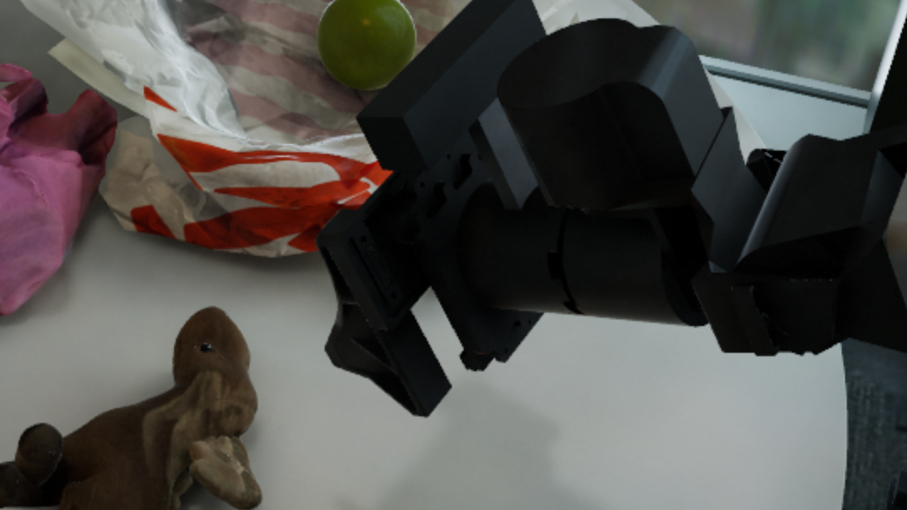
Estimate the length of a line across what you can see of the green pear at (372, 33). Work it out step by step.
Real size ≈ 6.7 cm
Opposite edges: (324, 67), (407, 10)
Size in pixels = √((407 - 324)² + (67 - 10)²) = 101 px
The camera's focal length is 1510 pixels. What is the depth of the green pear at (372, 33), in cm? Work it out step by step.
Depth = focal length × real size / size in pixels = 1510 × 6.7 / 101 = 100.2 cm
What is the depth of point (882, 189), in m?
0.542
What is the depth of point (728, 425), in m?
0.869
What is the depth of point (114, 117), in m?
0.922
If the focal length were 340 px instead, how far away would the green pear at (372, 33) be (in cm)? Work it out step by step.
Depth = focal length × real size / size in pixels = 340 × 6.7 / 101 = 22.6 cm
